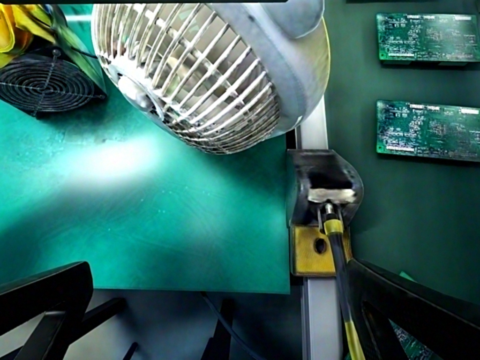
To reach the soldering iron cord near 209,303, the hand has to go left.
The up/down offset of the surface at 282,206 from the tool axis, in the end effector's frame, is 9.7 centimetres down.
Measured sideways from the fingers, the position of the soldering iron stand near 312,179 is 9.8 centimetres to the right.
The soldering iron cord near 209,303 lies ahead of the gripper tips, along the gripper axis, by 25.9 centimetres.
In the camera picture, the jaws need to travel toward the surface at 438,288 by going down.
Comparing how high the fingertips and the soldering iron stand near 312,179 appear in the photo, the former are lower.
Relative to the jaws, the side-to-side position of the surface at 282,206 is 7.0 centimetres to the right.
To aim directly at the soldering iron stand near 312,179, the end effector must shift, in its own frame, down.
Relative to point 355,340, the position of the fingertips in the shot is higher.
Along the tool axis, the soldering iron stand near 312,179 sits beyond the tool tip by 23.4 centimetres.
